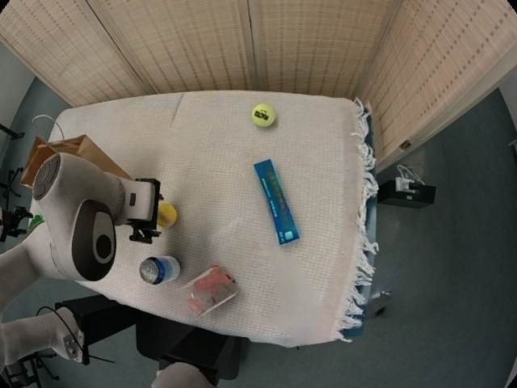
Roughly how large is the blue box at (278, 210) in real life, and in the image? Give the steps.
True size ~ 20.5 cm
Edge pixels: (262, 161), (289, 242)
Size in pixels = sqrt((289 - 262)**2 + (242 - 161)**2) = 85 px
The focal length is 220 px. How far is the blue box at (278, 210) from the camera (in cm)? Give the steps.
Depth = focal length * true size / size in pixels = 220 * 20.5 / 85 = 53.1 cm
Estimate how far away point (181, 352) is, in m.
0.499
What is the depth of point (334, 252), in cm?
52.0
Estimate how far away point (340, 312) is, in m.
0.480
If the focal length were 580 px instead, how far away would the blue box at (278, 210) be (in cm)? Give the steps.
Depth = focal length * true size / size in pixels = 580 * 20.5 / 85 = 139.9 cm
